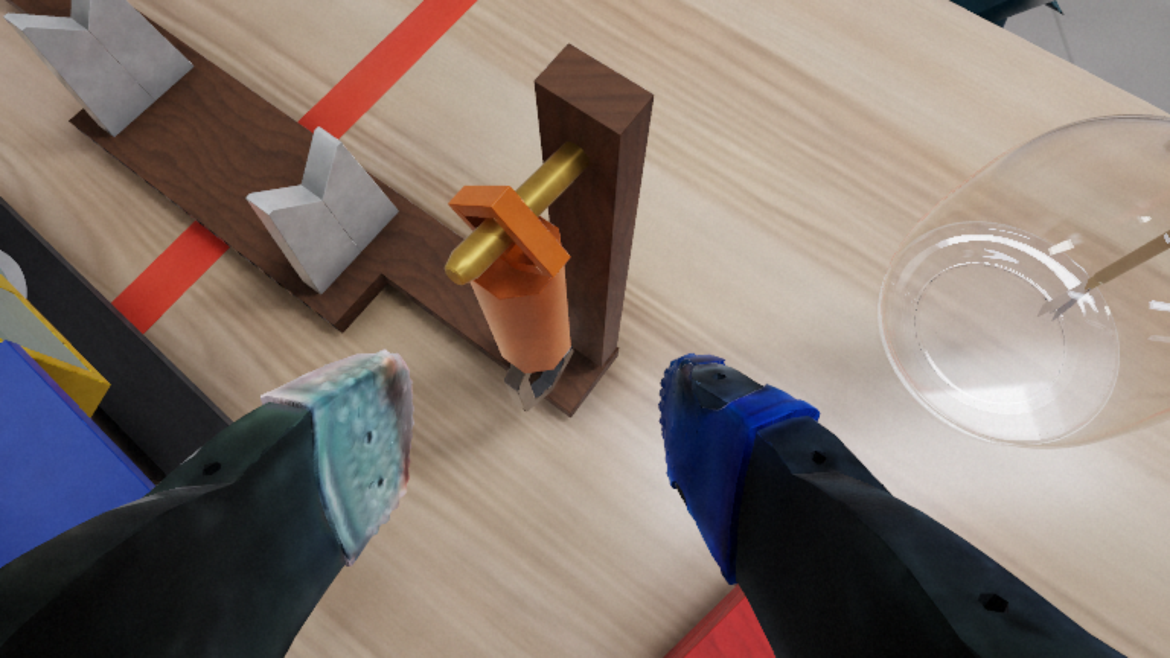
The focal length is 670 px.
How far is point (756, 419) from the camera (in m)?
0.084
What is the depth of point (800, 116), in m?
0.290
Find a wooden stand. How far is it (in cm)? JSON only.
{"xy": [293, 238], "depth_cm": 21.9}
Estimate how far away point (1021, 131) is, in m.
0.287
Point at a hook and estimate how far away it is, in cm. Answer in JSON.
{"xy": [526, 281], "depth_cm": 12.4}
